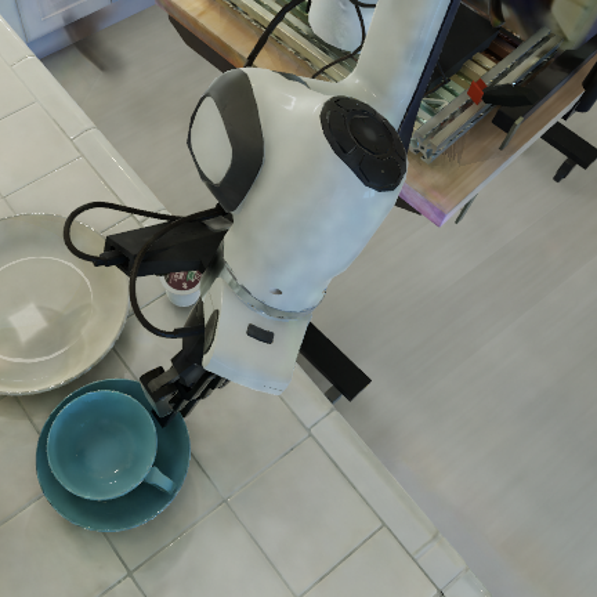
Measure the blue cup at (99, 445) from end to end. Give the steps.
Physical size ≈ 10.2 cm
Edges: (47, 450), (157, 440)
Apparent size = √((157 − 47)² + (450 − 440)²) = 110 px
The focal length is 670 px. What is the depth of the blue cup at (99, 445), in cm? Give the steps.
Depth = focal length × physical size / apparent size = 670 × 10.2 / 110 = 62.1 cm
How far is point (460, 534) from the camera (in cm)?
153.8
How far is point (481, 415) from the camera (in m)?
1.669
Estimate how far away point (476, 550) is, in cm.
152.2
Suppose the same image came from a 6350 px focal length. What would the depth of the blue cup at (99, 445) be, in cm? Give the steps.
Depth = focal length × physical size / apparent size = 6350 × 10.2 / 110 = 588.8 cm
